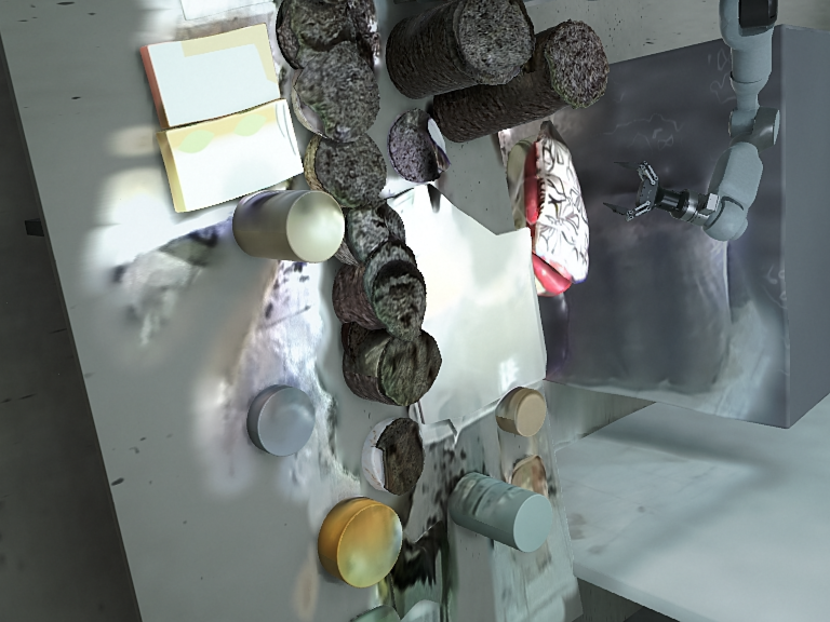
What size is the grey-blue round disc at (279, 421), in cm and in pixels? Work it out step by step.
Real size ~ 16.6 cm
Edge pixels: (269, 453), (292, 386)
Size in pixels = sqrt((292 - 269)**2 + (453 - 386)**2) = 71 px
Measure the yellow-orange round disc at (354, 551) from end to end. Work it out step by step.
Real size ~ 21.5 cm
Edge pixels: (340, 579), (379, 502)
Size in pixels = sqrt((379 - 340)**2 + (579 - 502)**2) = 86 px
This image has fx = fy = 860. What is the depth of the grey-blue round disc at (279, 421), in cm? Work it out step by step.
Distance from the camera = focal length * real size / size in pixels = 860 * 16.6 / 71 = 201.1 cm
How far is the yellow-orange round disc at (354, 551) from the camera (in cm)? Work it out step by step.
Distance from the camera = focal length * real size / size in pixels = 860 * 21.5 / 86 = 215.0 cm
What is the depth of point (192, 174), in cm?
183.8
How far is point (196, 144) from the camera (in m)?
1.83
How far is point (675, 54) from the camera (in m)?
3.07
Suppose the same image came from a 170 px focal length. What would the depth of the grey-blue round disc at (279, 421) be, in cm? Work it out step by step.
Distance from the camera = focal length * real size / size in pixels = 170 * 16.6 / 71 = 39.7 cm
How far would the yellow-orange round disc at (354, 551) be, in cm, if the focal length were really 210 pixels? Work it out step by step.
Distance from the camera = focal length * real size / size in pixels = 210 * 21.5 / 86 = 52.5 cm
